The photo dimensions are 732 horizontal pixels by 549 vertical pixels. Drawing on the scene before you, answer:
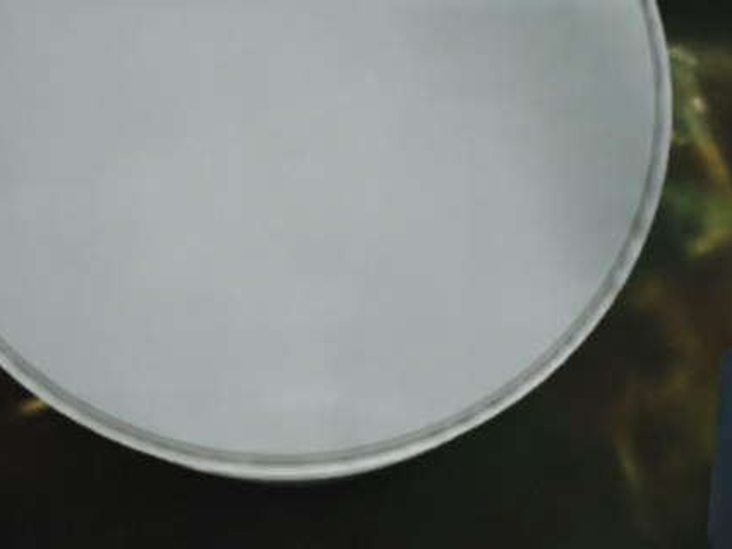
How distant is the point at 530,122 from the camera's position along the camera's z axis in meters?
0.101

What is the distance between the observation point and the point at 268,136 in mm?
100

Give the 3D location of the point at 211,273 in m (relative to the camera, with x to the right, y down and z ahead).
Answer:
(-0.014, 0.000, 0.097)

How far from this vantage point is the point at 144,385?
0.309 ft

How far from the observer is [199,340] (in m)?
0.095

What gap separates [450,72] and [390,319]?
0.083ft

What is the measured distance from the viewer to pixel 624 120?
0.335 ft

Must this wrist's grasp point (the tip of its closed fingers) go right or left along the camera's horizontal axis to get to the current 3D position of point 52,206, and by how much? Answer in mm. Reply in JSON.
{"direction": "left", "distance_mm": 23}

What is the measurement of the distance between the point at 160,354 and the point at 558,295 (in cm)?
3.7

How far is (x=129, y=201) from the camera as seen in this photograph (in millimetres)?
98

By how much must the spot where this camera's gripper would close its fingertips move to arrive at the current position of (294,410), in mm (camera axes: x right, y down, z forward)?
(-1, -2, -15)

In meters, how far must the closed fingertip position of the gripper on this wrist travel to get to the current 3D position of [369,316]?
0.017

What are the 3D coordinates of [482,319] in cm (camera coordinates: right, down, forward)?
(1.1, 0.4, 9.7)

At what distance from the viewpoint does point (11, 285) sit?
3.76 inches

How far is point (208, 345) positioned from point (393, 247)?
1.9cm

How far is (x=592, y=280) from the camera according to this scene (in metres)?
0.099

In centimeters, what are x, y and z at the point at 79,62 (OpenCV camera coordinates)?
(-2.7, -2.0, 10.0)

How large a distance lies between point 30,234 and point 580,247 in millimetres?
51

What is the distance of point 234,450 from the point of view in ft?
0.307
